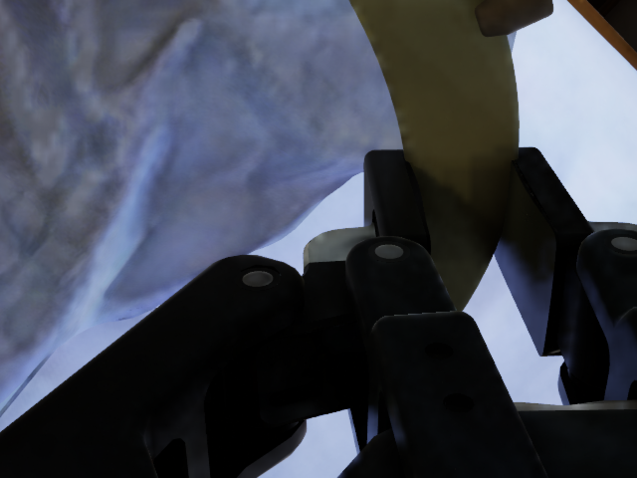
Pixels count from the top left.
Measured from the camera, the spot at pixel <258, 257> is 4.9 inches away.
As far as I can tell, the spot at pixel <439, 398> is 3.6 inches from the camera.
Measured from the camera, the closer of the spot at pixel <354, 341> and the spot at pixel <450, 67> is the spot at pixel <354, 341>.
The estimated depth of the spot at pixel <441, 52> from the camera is 5.9 inches.
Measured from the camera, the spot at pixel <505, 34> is 5.9 inches away.
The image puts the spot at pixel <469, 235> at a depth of 6.6 inches.
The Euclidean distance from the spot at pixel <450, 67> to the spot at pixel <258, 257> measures 2.0 inches.
